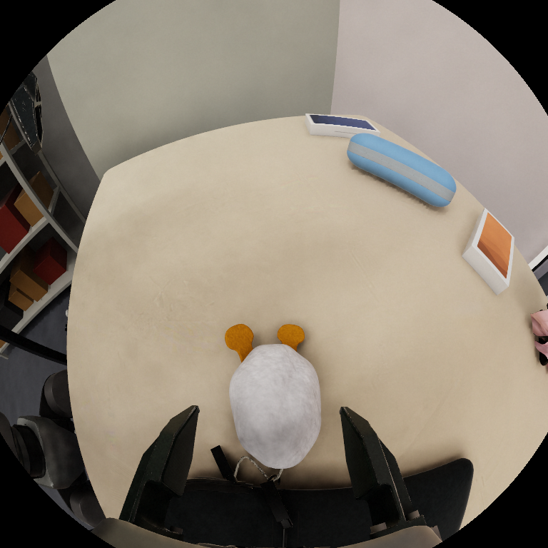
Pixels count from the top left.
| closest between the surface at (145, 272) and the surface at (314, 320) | The surface at (314, 320). |
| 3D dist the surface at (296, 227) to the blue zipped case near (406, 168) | 0.204 meters. |
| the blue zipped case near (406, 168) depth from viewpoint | 0.265 meters. |
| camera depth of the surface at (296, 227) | 0.264 meters. |
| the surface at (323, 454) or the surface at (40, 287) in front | The surface at (323, 454). |
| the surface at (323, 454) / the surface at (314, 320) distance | 0.126 meters. |
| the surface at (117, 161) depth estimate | 0.433 meters. |
